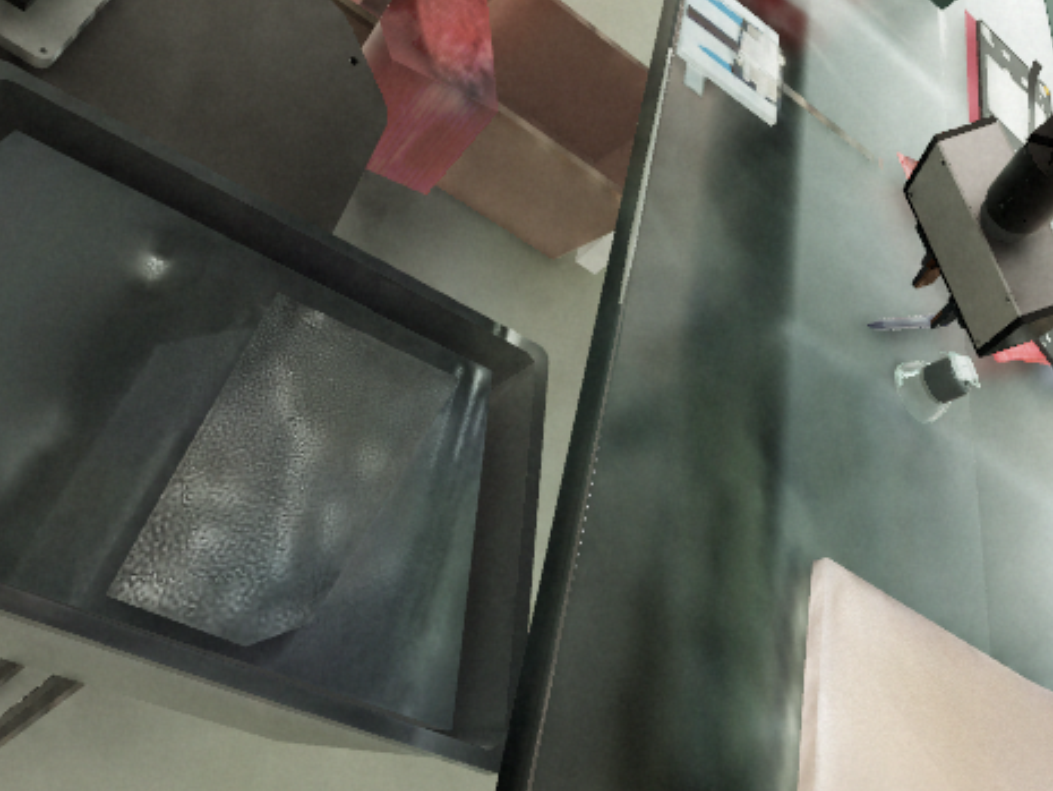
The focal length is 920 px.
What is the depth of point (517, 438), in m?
0.696
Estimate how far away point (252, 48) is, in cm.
106.9
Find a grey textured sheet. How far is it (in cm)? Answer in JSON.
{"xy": [266, 499], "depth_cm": 56.2}
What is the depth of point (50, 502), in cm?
51.3
